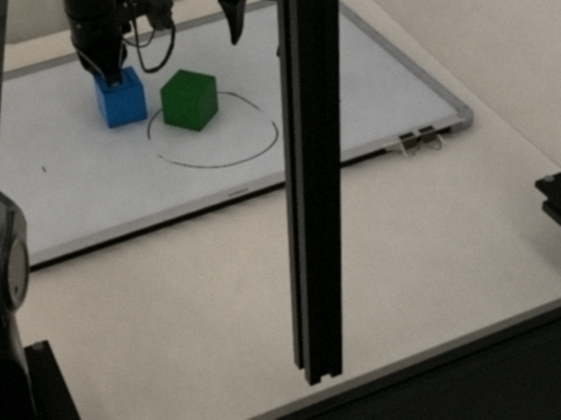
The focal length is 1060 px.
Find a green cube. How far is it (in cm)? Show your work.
Position in the image: (178, 97)
Endpoints: (183, 128), (195, 72)
Apparent size = √((195 - 183)² + (128 - 72)²) = 57 px
Physical size ≈ 6.7 cm
Distance from the camera = focal length × physical size / apparent size = 1060 × 6.7 / 57 = 124.6 cm
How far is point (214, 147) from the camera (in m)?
1.18
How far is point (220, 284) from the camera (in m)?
1.02
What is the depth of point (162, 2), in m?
1.19
